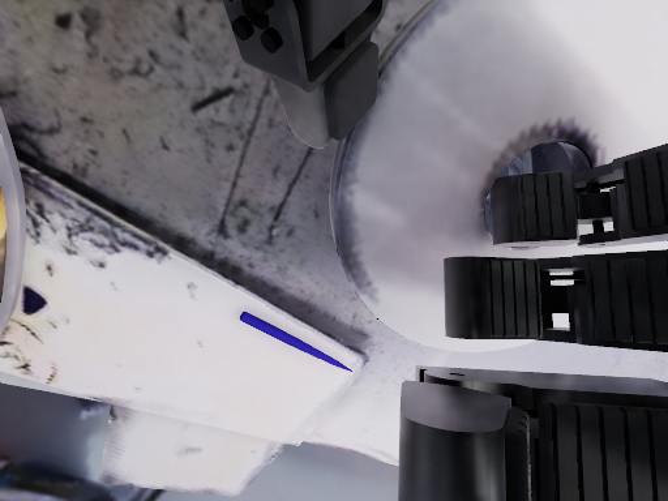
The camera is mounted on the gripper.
Q: Let me know the depth of the blue pen at (299, 342). (in cm)
A: 22.2 centimeters
Q: How far off is the spot at (110, 209) from whoever took this picture (cm)?
A: 18.8 centimeters
Q: The spot at (598, 318) and the spot at (457, 389): which of them is farther from the lens?
A: the spot at (598, 318)
Q: Using depth, how far is the spot at (110, 209) from the blue pen at (299, 342) (cm)?
A: 12.8 centimeters
